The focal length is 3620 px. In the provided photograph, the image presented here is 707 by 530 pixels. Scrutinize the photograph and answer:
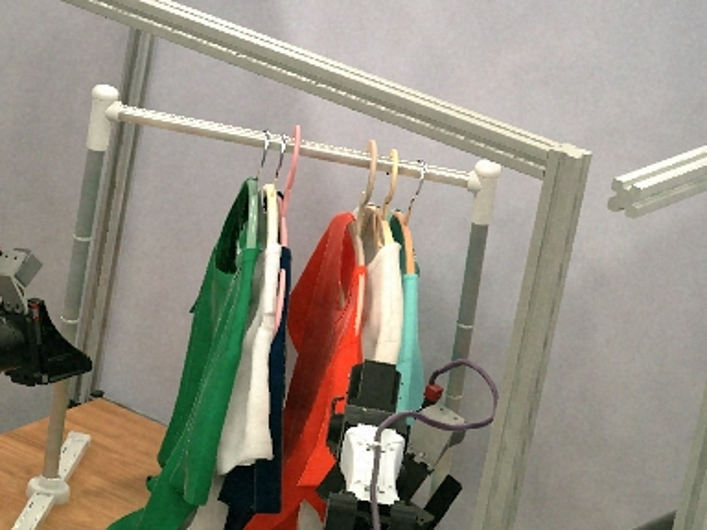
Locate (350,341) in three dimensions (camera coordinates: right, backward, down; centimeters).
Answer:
(-0.3, -425.3, 9.0)

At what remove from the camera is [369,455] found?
3.799 m

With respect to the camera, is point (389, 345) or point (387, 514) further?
point (389, 345)

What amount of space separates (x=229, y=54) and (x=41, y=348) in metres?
0.905

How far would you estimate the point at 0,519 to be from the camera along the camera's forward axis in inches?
178.62

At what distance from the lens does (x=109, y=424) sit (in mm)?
4882

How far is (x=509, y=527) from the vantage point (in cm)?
339.3

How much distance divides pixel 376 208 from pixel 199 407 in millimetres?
364

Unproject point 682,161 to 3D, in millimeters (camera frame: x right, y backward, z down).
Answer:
(304, -3354, -96)

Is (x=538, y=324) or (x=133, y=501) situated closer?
(x=538, y=324)

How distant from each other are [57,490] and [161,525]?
259 mm

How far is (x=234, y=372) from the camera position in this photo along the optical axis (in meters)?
4.280

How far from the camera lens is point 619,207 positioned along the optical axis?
3.270m

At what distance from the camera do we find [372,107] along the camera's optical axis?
336.2cm

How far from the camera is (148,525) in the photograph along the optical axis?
173.25 inches

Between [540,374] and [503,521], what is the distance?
0.483 ft

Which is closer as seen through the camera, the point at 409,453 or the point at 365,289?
the point at 409,453
